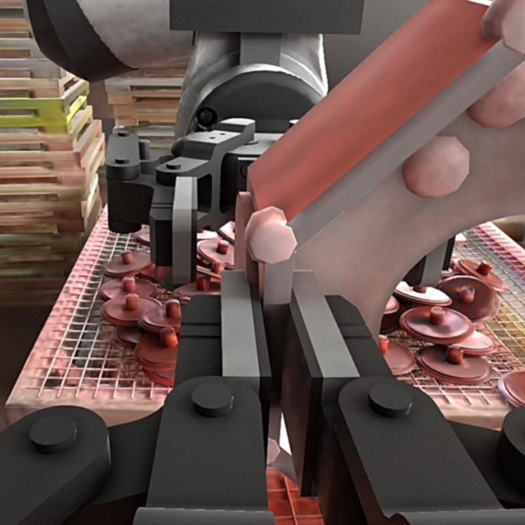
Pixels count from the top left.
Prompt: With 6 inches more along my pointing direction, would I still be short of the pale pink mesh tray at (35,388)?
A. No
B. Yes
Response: B

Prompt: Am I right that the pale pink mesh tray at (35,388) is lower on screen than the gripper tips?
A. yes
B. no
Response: A

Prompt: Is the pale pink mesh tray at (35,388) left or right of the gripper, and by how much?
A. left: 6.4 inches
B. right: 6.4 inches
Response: A

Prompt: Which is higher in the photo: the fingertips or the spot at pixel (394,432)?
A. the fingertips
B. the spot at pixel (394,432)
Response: A

